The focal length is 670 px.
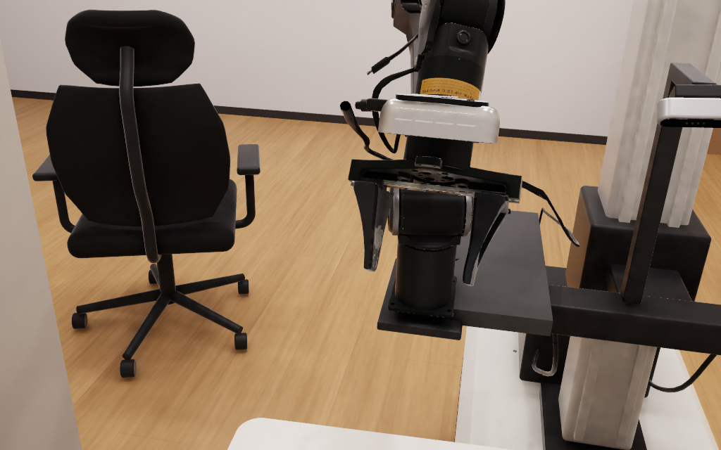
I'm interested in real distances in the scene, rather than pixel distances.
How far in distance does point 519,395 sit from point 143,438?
1.033m

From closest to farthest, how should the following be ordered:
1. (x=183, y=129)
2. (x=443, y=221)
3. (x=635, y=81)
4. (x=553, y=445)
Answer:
(x=443, y=221)
(x=635, y=81)
(x=553, y=445)
(x=183, y=129)

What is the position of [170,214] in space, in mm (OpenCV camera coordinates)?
(-552, -30, 1929)

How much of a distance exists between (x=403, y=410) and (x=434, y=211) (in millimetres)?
1287

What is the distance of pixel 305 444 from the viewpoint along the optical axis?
0.775 m

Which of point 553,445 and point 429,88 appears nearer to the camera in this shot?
point 429,88

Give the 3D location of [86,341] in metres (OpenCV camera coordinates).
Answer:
(-0.902, 0.384, 2.195)

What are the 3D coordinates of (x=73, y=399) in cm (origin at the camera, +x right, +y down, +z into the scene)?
(-83.4, 50.6, 193.5)

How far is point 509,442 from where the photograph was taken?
1244 millimetres

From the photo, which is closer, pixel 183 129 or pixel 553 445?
pixel 553 445

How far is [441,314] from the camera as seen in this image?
80.6 cm

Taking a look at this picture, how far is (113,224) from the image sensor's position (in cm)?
192.8

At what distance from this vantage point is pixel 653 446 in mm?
1245

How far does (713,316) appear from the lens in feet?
2.875

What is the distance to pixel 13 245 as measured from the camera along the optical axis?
108.5cm

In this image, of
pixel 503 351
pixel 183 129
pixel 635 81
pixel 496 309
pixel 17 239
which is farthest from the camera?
pixel 183 129

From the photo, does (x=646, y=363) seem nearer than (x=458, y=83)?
No

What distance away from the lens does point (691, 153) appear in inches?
37.13

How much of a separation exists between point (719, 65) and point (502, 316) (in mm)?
453

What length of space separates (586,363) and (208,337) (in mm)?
1428

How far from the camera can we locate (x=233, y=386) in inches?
78.92

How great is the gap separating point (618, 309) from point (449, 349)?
4.424ft

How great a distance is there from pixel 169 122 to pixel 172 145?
0.068m
